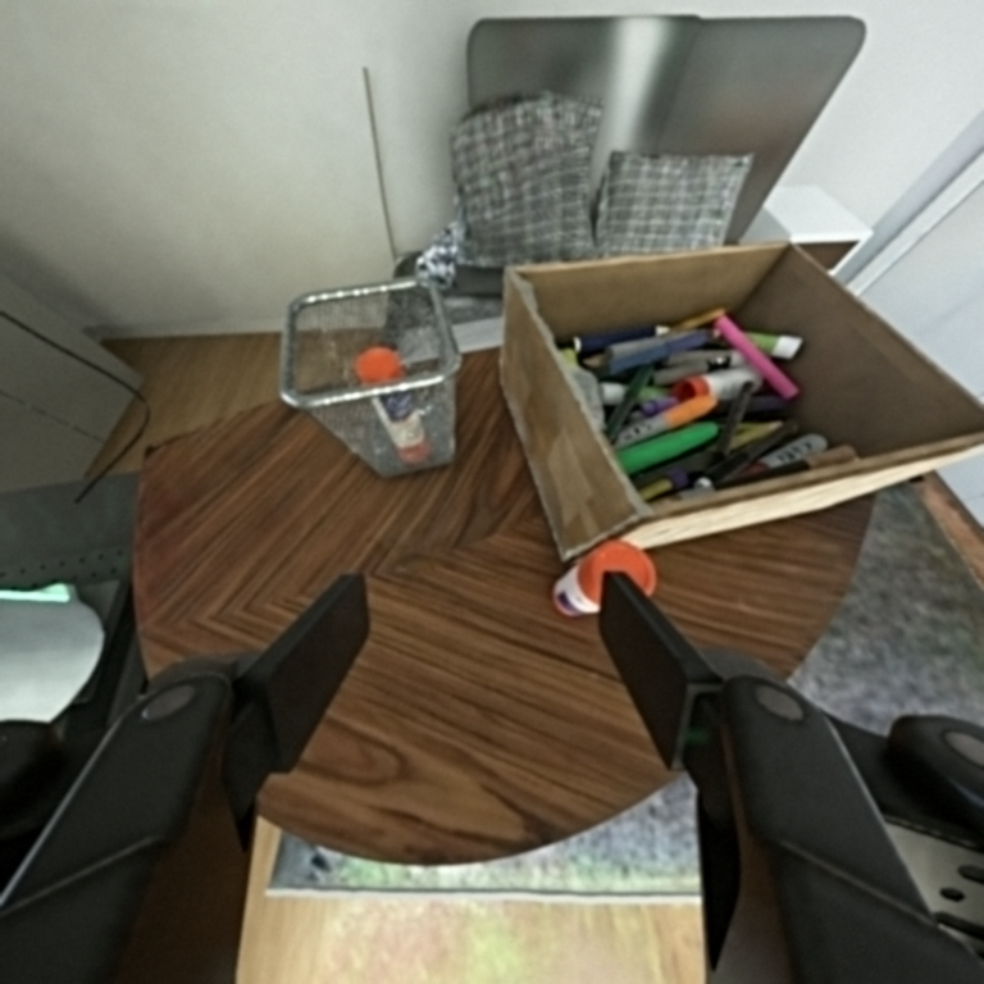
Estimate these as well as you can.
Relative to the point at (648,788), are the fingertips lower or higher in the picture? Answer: higher
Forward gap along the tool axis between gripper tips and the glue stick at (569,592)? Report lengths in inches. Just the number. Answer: 2.5
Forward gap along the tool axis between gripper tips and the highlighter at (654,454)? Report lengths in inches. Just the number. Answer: 4.4
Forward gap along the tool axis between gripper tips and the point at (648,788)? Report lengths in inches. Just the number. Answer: 1.5
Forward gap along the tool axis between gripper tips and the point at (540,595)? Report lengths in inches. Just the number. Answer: 4.2
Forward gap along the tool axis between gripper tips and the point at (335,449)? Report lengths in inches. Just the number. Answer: 7.4
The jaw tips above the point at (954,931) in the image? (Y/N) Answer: Y
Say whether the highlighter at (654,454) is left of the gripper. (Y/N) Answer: N
